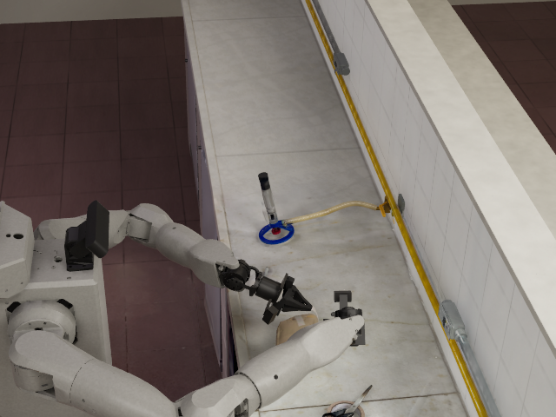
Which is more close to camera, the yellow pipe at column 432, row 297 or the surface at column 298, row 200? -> the yellow pipe at column 432, row 297
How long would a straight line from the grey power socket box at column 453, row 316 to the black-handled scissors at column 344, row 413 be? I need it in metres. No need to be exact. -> 0.4 meters
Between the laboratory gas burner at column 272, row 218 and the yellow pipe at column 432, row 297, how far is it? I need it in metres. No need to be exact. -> 0.6 meters
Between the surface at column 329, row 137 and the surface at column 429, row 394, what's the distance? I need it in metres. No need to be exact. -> 1.3 meters
